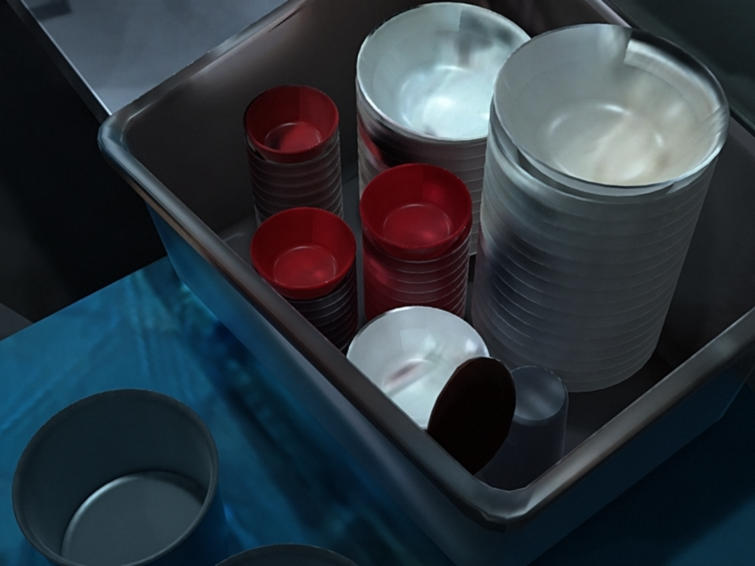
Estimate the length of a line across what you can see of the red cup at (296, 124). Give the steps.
True size ≈ 7.5 cm
Opposite edges: (243, 124), (337, 124)
Size in the image = 337 - 243 = 94 px
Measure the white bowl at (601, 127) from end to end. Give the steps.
True size ≈ 15.6 cm
Opposite edges: (493, 101), (730, 118)
Size in the image = sqrt((730 - 493)^2 + (118 - 101)^2) = 238 px
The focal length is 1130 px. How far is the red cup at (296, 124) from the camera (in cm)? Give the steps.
Distance from the camera = focal length * true size / size in the image = 1130 * 7.5 / 94 = 90.2 cm
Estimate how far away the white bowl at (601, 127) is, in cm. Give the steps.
Distance from the camera = focal length * true size / size in the image = 1130 * 15.6 / 238 = 74.1 cm
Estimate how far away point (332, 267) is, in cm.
90.5
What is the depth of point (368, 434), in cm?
81.8
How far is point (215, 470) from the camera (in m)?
0.780
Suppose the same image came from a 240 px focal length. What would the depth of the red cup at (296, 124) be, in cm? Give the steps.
Distance from the camera = focal length * true size / size in the image = 240 * 7.5 / 94 = 19.1 cm
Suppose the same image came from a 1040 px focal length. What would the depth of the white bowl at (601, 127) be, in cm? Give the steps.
Distance from the camera = focal length * true size / size in the image = 1040 * 15.6 / 238 = 68.2 cm
